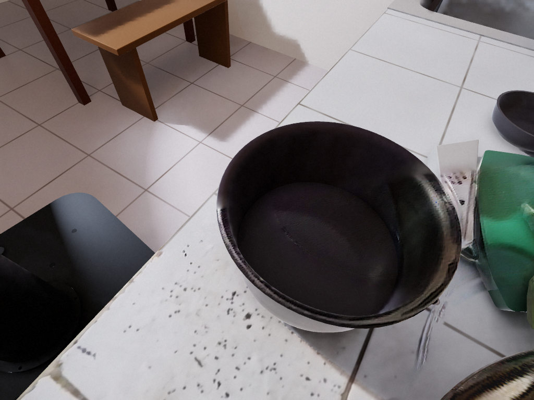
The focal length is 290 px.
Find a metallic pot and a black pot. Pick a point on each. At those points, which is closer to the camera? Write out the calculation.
Metallic pot: at (484, 367), depth ≈ 12.5 cm
Black pot: at (332, 232), depth ≈ 27.7 cm
Depths: 12.5 < 27.7
Closer: metallic pot
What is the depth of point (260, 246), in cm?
26.4
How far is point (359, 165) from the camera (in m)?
0.278
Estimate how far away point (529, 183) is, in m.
0.310
